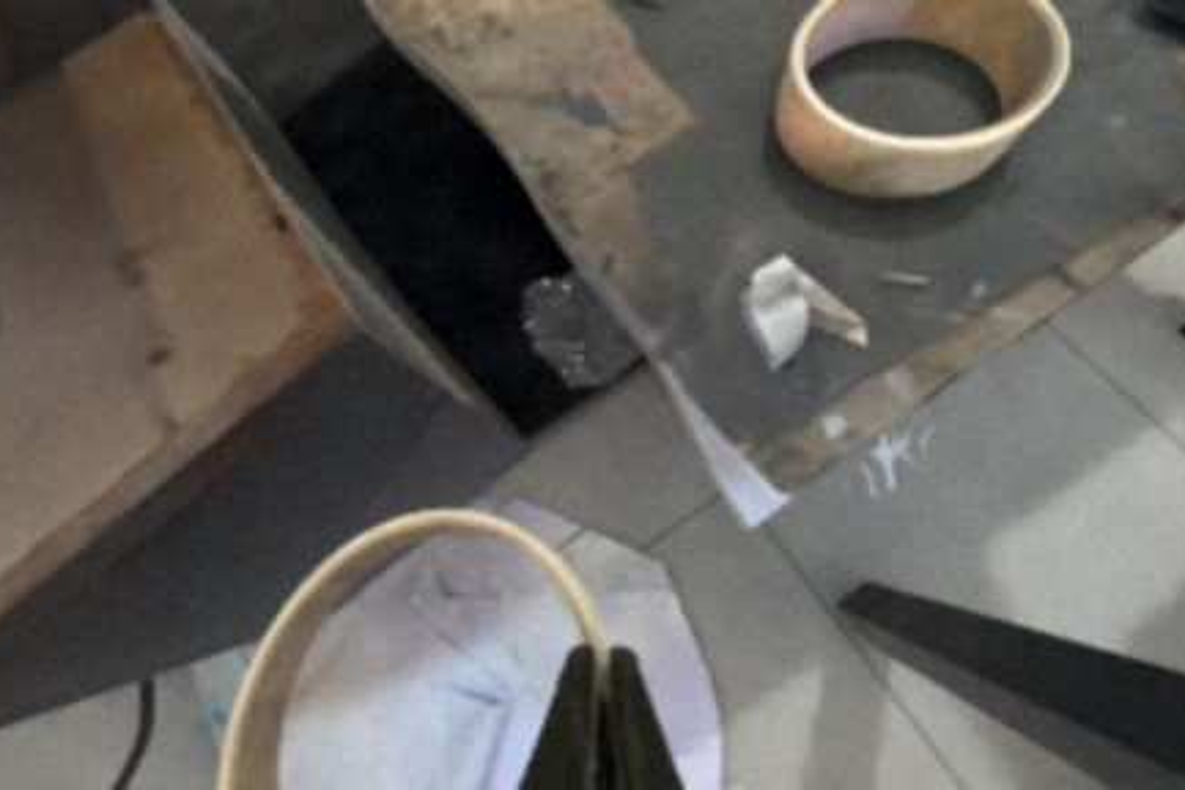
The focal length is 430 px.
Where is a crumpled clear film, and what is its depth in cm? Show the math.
Pixel: (582, 338)
Opposite edges: (540, 279), (622, 369)
Span in the image = √((622 − 540)² + (369 − 279)²) = 122 px
Actual span ≈ 5.2 cm
Distance = focal length × actual span ÷ span in the image = 430 × 5.2 ÷ 122 = 18.3 cm
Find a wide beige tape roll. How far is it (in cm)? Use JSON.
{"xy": [868, 160], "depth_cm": 15.9}
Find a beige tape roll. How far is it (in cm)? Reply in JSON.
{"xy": [264, 706], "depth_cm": 10.1}
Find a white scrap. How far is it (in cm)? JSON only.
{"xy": [774, 292], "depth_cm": 16.0}
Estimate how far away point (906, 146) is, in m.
0.15
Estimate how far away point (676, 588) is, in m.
0.50
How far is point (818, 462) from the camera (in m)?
0.15
